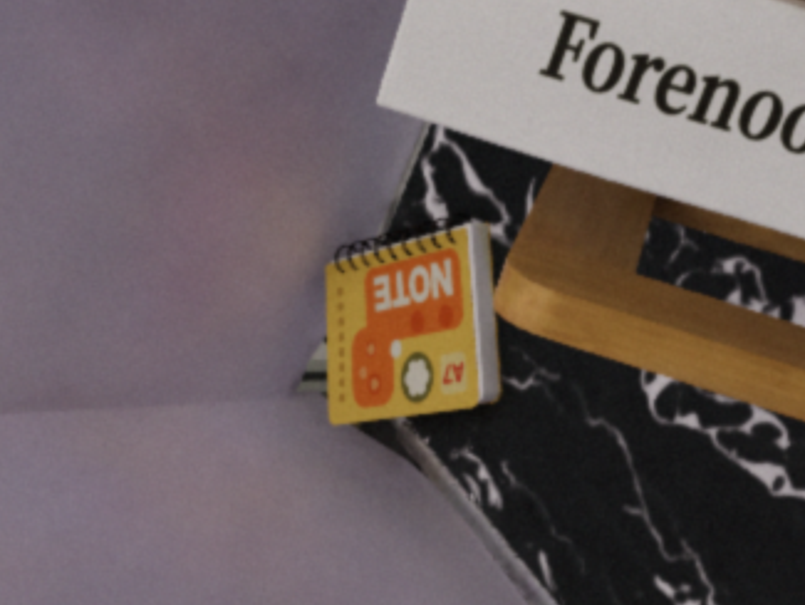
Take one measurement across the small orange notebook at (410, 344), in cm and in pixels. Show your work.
Real size ≈ 8.4 cm
Opposite edges: (402, 230), (416, 413)
Apparent size = √((416 − 402)² + (413 − 230)²) = 184 px
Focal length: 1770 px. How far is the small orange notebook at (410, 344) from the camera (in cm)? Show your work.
Depth = focal length × real size / apparent size = 1770 × 8.4 / 184 = 80.8 cm
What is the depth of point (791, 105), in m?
0.342
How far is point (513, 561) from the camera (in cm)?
79.3
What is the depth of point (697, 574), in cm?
68.4
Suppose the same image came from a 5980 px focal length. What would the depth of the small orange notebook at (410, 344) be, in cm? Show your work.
Depth = focal length × real size / apparent size = 5980 × 8.4 / 184 = 273.0 cm
